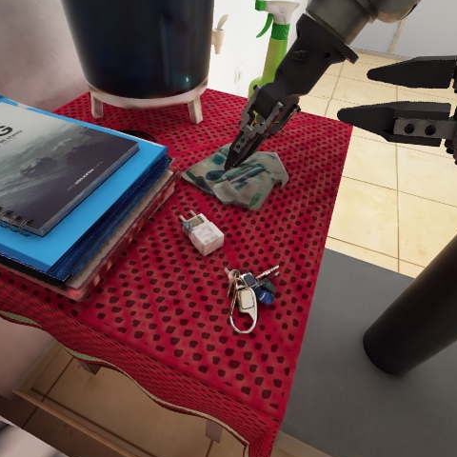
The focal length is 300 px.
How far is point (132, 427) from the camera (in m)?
0.86
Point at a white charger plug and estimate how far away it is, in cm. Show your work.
Pixel: (207, 245)
Edges: (191, 219), (216, 249)
Size in pixels = √((216 - 191)² + (249 - 219)²) = 39 px
True size ≈ 5.3 cm
Depth = focal length · true size / size in pixels = 300 · 5.3 / 39 = 40.8 cm
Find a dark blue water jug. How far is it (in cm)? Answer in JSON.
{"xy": [135, 54], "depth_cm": 46.9}
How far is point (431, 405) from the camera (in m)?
0.72
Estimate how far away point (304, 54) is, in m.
0.32
